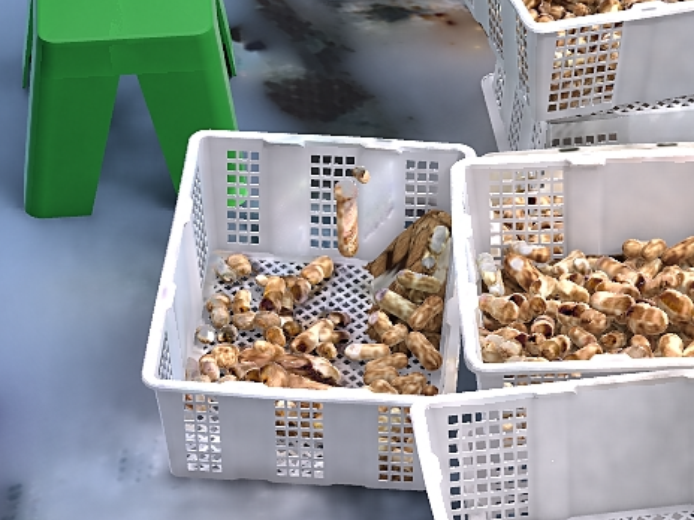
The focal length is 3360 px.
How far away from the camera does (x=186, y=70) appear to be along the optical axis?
4187 mm

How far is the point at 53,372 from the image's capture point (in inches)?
159.56

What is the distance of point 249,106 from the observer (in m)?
4.463

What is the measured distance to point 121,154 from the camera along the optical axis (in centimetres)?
438.5

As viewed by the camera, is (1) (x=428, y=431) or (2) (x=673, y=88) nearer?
(1) (x=428, y=431)

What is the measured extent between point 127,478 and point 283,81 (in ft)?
2.610

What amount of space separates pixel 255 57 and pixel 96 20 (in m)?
0.410

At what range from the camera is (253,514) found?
12.661 ft

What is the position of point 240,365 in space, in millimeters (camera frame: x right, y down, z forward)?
(-128, 126, 4011)

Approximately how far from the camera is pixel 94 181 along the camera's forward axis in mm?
4259

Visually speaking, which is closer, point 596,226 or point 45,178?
point 596,226

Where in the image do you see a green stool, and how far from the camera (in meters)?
(63,11), 4.202 meters

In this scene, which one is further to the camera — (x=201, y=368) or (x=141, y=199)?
(x=141, y=199)

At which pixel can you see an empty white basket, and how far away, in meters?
[672, 431], 3.599 meters

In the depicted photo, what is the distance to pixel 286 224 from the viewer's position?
4185mm

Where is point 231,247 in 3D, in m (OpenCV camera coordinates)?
(-0.145, -0.016, 4.212)

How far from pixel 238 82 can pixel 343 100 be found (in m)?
0.147

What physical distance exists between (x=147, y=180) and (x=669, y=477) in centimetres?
99.8

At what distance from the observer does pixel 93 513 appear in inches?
152.09
